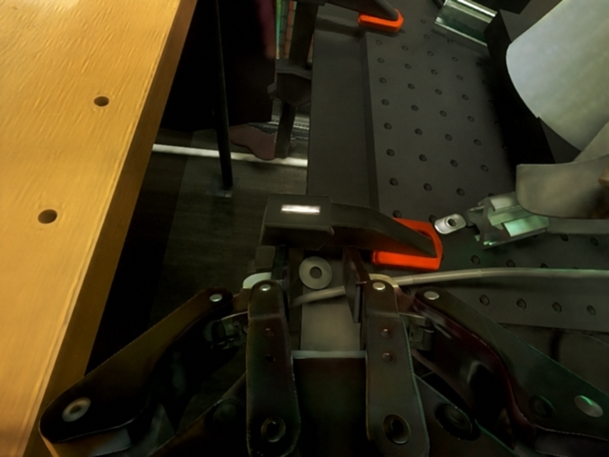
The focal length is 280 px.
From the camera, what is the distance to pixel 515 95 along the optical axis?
8.28 inches

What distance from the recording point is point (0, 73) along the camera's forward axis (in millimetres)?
172

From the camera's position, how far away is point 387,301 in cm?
10.1

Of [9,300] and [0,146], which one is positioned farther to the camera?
[0,146]

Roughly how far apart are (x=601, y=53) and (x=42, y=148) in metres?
0.317

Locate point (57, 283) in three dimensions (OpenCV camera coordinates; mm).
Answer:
(-114, 26, 132)

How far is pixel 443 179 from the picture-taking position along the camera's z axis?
205mm

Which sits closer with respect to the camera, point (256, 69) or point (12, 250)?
point (12, 250)

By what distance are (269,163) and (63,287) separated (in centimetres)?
113.3

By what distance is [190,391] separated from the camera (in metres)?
0.093

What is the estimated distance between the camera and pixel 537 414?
6.4 centimetres

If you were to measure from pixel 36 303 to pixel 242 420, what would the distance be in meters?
0.122

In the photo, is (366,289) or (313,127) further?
(313,127)

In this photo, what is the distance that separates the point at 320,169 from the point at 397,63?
0.134 metres

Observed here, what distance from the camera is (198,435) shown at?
64 mm

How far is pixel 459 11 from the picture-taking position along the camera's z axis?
0.262 meters

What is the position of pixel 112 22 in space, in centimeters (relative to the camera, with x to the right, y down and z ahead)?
(-13.9, -14.9, 20.6)
